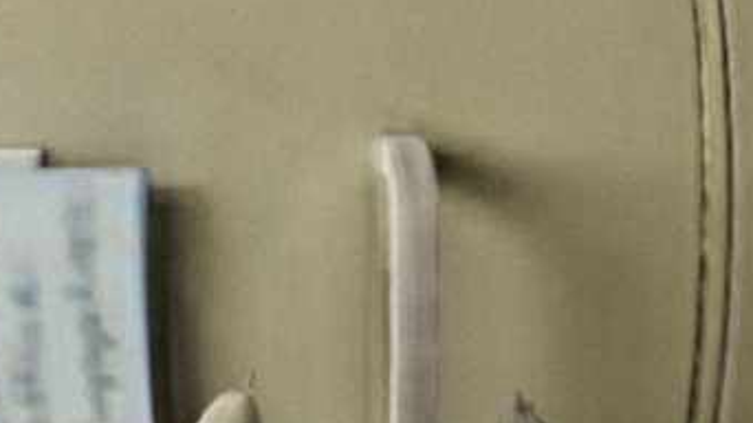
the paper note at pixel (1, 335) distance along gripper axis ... 0.028 meters
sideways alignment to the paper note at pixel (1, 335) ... left 0.099 meters
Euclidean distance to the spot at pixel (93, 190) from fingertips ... 0.086 meters
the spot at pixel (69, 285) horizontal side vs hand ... left
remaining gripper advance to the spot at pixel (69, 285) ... 0.029 meters
